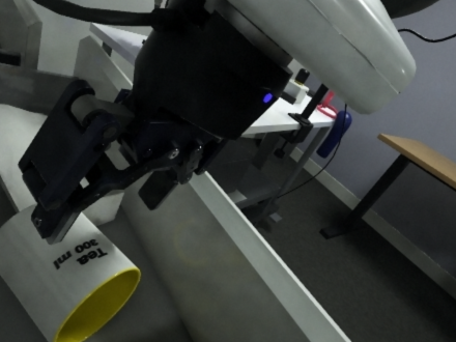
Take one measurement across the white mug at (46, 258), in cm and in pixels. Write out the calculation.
Physical span ≈ 12.3 cm
Edges: (8, 220), (108, 321)
Apparent span = √((108 − 8)² + (321 − 220)²) = 142 px
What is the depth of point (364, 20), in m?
0.079
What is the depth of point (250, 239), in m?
0.253
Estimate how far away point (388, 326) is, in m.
1.549
